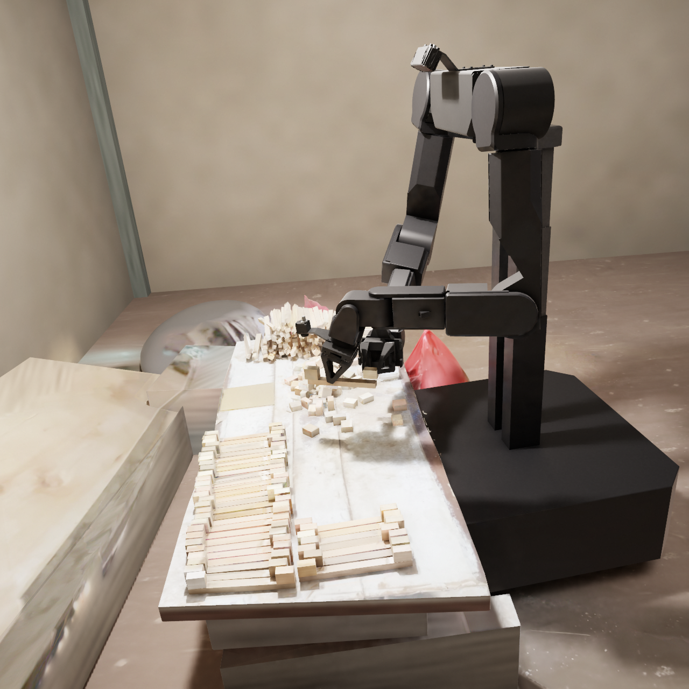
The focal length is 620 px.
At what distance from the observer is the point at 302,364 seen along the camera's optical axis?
175.0cm

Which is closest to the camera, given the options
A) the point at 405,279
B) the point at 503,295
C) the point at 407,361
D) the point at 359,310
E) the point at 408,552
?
the point at 408,552

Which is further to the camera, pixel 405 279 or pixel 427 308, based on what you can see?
pixel 405 279

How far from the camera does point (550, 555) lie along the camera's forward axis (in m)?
1.402

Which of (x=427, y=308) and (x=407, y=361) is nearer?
(x=427, y=308)

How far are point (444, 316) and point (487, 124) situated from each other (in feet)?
1.162

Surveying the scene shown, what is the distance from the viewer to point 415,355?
82.07 inches

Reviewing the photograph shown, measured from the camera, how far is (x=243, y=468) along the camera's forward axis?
1.315m

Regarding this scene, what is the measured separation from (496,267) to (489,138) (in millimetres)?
453

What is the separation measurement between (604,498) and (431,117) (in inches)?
36.87

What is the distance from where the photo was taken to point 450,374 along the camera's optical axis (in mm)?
2048

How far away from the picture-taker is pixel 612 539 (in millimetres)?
1415

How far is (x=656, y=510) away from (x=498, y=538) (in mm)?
374

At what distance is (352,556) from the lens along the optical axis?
1055 mm

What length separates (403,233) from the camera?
63.21 inches

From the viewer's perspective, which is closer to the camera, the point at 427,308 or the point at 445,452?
the point at 427,308

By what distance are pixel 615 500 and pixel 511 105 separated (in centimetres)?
87.0

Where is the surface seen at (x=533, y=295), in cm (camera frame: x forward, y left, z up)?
(114.0, -34.6, 9.0)

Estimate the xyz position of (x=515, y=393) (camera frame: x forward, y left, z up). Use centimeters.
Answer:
(149.2, -40.9, -11.7)

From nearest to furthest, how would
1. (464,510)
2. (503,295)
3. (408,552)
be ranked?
(408,552) → (503,295) → (464,510)

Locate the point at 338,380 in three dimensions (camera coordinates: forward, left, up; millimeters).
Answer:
(1345, 13, -77)

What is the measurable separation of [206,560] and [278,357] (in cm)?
83.1

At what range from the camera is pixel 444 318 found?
1.210m
